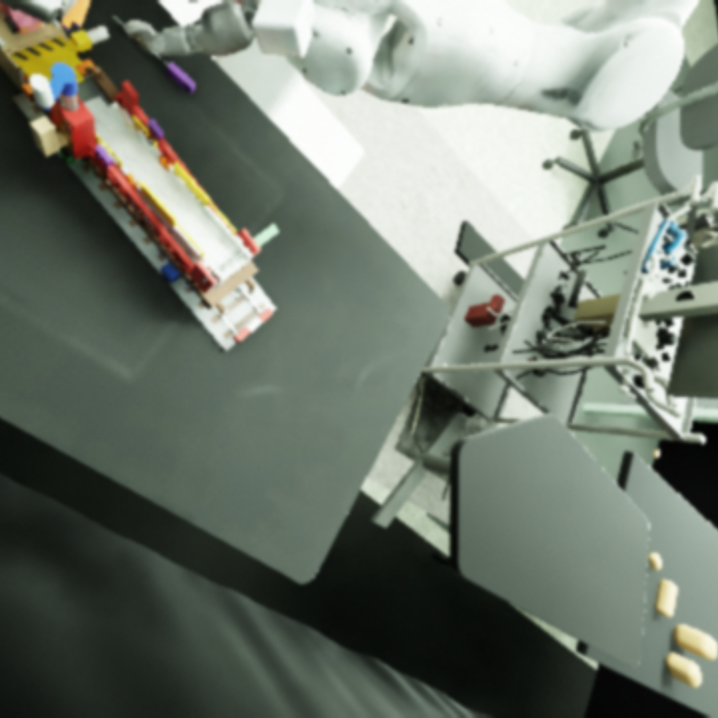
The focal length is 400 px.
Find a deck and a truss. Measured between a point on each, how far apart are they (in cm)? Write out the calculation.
Deck: at (118, 124), depth ≈ 50.5 cm
Truss: at (126, 92), depth ≈ 47.4 cm
Offset in the image plane ≈ 3.2 cm
Depth offset = 50.5 - 47.4 = 3.1 cm
Total distance = √(offset in the image plane² + depth offset²) = √(3.2² + 3.1²) = 4.5 cm
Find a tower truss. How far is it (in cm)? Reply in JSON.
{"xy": [86, 144], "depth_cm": 46.3}
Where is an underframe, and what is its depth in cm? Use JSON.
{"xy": [222, 292], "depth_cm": 55.4}
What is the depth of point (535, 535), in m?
0.88
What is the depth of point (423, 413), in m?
1.66
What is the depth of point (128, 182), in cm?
49.3
